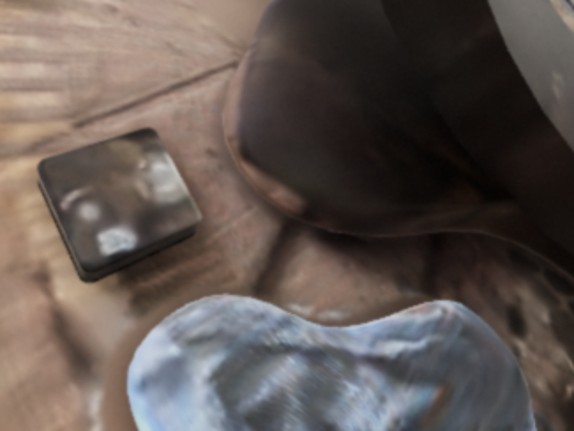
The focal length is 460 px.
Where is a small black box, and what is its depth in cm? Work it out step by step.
Pixel: (105, 198)
Opposite edges: (92, 143), (145, 257)
Apparent size = √((145 − 92)² + (257 − 143)²) = 126 px
Real size ≈ 4.9 cm
Distance from the camera = focal length × real size / apparent size = 460 × 4.9 / 126 = 17.9 cm
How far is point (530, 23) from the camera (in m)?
0.203
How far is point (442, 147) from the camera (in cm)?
22.1
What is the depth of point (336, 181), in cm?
19.4
